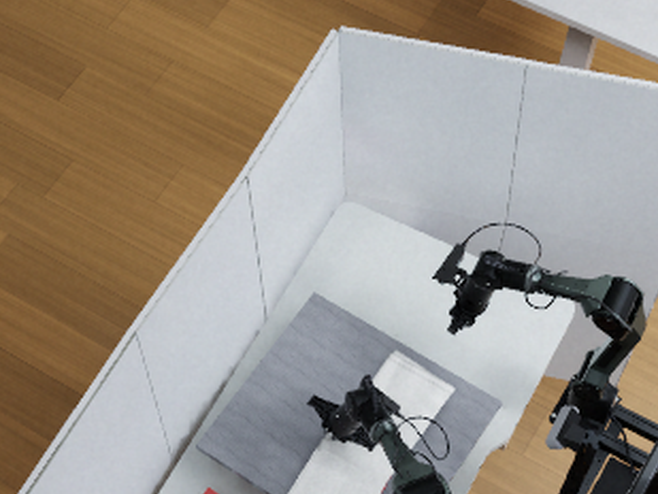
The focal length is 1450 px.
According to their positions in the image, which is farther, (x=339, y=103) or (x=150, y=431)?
(x=339, y=103)

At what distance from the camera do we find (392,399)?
3.113m

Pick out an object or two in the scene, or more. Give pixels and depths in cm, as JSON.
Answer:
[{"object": "board", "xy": [260, 414], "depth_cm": 309.6}]

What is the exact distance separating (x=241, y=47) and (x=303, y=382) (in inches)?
70.25

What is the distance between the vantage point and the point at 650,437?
315.0 centimetres

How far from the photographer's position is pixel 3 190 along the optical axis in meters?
4.346

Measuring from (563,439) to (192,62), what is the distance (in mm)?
2368

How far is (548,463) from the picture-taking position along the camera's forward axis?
3938 mm

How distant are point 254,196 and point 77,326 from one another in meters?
1.353

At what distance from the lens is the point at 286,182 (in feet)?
10.109

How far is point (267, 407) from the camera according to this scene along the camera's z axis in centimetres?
310.4

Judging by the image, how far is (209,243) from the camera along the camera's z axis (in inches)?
110.71

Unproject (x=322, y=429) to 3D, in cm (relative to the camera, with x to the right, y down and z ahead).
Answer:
(-1.3, 38.6, 308.3)

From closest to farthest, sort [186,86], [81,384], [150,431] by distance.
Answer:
[150,431]
[81,384]
[186,86]

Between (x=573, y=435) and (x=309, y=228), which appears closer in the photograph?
(x=573, y=435)

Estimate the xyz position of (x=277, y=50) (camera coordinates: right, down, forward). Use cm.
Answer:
(-16.4, -62.7, 464.4)

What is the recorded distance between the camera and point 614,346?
286.9 centimetres

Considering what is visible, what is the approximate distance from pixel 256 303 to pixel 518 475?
1.088 m
